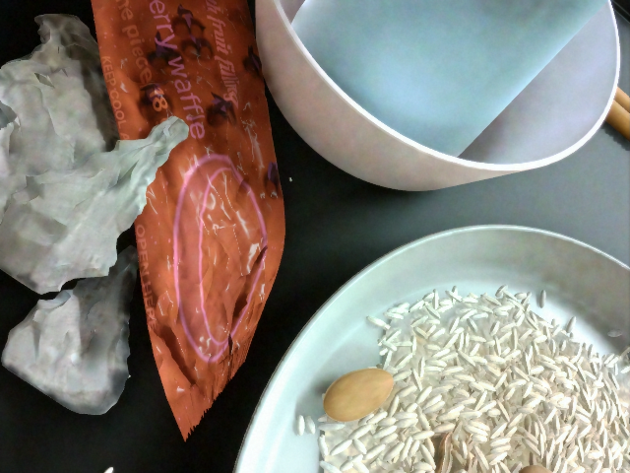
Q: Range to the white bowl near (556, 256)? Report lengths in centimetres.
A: 18.7 cm
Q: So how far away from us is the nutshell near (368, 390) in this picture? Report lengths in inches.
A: 6.0 in
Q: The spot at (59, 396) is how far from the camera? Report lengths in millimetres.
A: 132 mm
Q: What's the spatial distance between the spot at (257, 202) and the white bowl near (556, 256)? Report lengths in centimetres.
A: 10.1 cm
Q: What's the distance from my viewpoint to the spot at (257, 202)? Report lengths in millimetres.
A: 160 mm
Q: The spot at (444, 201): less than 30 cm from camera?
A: yes
